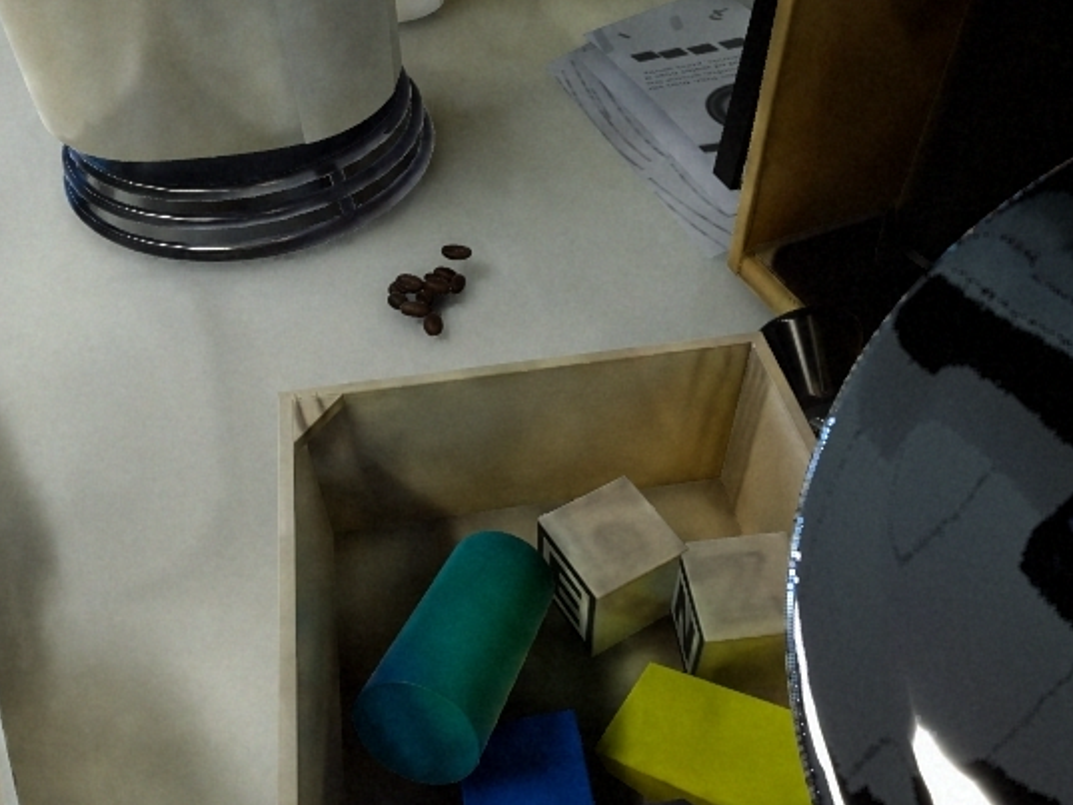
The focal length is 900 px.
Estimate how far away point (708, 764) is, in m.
0.21
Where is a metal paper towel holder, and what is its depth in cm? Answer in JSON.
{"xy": [224, 176], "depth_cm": 35.9}
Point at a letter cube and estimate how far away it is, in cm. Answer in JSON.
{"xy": [586, 540], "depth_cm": 23.5}
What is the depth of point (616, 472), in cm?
27.7
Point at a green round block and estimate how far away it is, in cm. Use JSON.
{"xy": [422, 716], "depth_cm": 18.9}
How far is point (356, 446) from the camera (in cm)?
24.8
